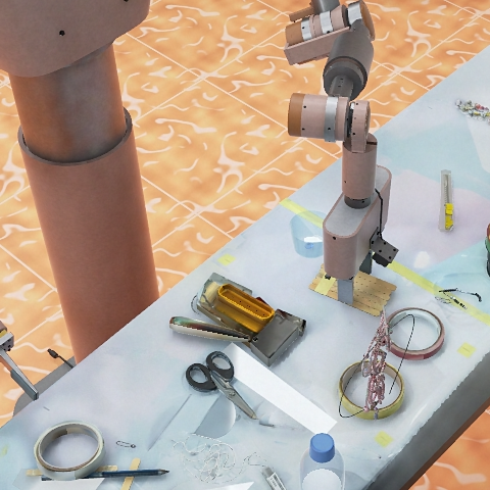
0.04 meters of clearance, enough for the tape roll seen at (70, 473)? (yes/no)
=> no
Estimate the camera's range to the tape roll seen at (70, 473). Report lengths in m. Number only.
=> 1.29
how far away is the long flat strip from the camera in this shot
Report lengths in m. Number only.
=> 1.40
From this vantage point, how far off is the black handled scissors, in m? Number only.
=> 1.41
